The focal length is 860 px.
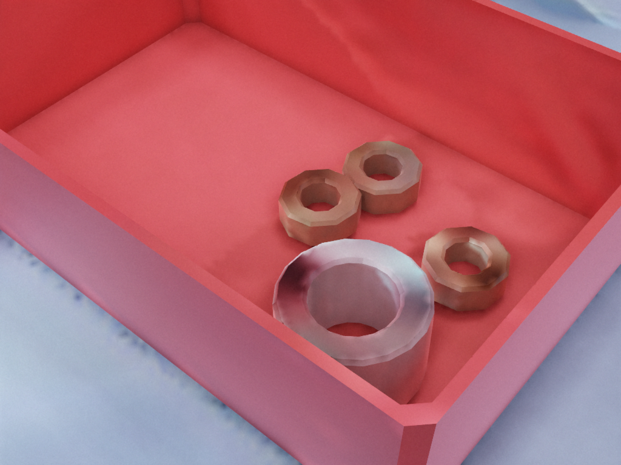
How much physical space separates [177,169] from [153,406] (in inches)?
3.30

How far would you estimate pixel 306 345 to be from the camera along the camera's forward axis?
0.523 feet

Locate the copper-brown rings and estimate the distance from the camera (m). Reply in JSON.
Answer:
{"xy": [367, 157], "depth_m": 0.257}

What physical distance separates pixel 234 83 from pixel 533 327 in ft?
0.520

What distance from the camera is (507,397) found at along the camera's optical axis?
0.205 meters

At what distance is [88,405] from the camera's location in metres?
0.215

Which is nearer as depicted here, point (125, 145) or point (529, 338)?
point (529, 338)

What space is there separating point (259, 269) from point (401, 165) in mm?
53

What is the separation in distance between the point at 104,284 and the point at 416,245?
8.8 cm

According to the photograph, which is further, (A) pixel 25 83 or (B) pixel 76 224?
(A) pixel 25 83

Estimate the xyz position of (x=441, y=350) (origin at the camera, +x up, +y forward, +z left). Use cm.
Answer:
(-3.0, 22.1, -3.4)

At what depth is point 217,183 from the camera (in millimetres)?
264

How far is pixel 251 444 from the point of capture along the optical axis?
8.13 inches

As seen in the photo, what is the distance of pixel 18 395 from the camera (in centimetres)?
21.7

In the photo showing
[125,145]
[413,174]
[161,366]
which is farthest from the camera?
[125,145]

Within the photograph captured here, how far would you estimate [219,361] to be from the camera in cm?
19.5

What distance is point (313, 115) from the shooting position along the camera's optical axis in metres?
0.286

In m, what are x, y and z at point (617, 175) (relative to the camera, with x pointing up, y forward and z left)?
(0.016, 0.236, -0.084)
